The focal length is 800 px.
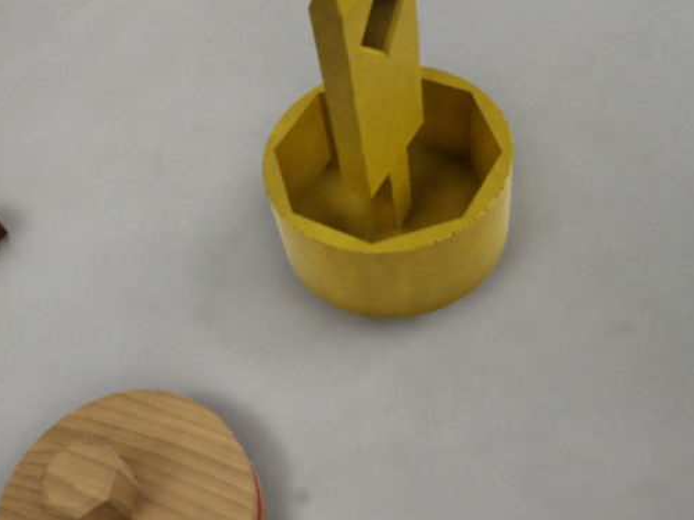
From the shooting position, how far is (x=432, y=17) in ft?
0.947

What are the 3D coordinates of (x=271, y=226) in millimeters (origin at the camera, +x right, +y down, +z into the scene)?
(-23, -10, 244)

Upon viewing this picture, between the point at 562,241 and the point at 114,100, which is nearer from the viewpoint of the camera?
the point at 562,241

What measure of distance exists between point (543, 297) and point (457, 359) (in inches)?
1.18

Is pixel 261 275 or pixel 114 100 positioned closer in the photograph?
pixel 261 275

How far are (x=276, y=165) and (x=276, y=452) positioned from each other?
0.248 feet

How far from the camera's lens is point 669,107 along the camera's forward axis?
0.251 meters

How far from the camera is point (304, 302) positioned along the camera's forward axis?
0.227 metres

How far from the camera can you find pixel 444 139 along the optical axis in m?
0.242

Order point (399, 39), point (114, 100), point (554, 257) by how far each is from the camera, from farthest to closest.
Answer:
point (114, 100)
point (554, 257)
point (399, 39)

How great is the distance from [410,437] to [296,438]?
0.029 metres

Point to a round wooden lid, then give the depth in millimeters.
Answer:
[121,472], 164 millimeters

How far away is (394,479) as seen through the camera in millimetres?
195

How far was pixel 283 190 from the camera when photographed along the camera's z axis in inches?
8.22

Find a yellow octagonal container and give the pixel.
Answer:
(421, 226)

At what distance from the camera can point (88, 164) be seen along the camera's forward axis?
0.884 ft

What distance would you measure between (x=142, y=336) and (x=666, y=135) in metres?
0.167

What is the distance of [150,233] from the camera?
24.9 centimetres

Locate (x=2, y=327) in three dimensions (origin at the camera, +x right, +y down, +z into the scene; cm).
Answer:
(-10.4, 2.0, 23.5)
